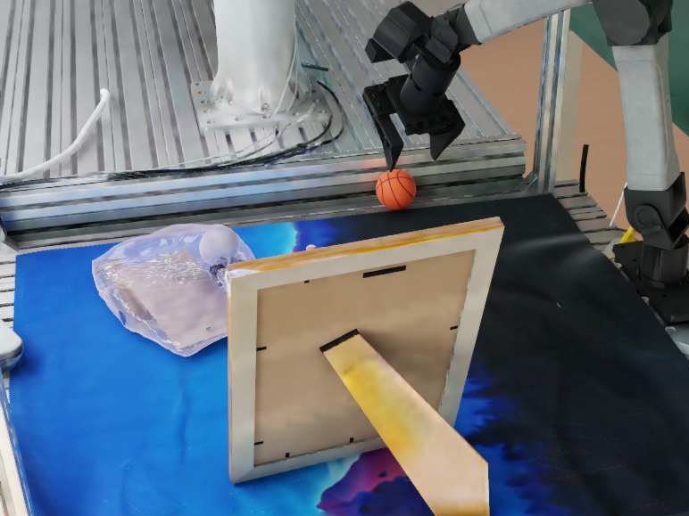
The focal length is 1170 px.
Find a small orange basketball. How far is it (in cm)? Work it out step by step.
Position in the image: (398, 187)
Opposite edges: (381, 175), (409, 203)
Size in the image = √((409 − 381)² + (203 − 175)²) = 40 px
Physical size ≈ 6.1 cm
Depth = focal length × physical size ÷ size in the image = 1170 × 6.1 ÷ 40 = 178.4 cm
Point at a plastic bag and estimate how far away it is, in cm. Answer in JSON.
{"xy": [151, 282], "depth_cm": 155.2}
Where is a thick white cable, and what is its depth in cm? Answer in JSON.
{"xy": [84, 132], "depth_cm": 185.7}
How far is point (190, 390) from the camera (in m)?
1.420
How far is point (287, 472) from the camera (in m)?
1.294
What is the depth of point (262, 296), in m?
1.053
